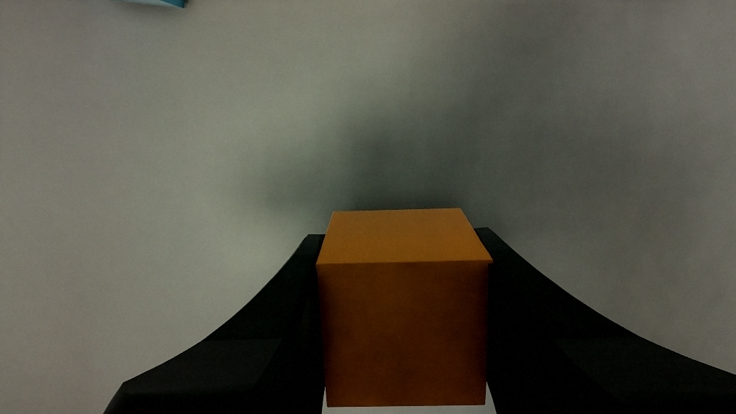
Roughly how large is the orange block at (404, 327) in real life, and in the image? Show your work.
Physical size ≈ 5.3 cm
Edge pixels: (403, 209), (406, 405)
Apparent size = √((406 - 403)² + (405 - 209)²) = 196 px
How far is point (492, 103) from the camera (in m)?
0.148
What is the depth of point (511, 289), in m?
0.086
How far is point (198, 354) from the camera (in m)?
0.069
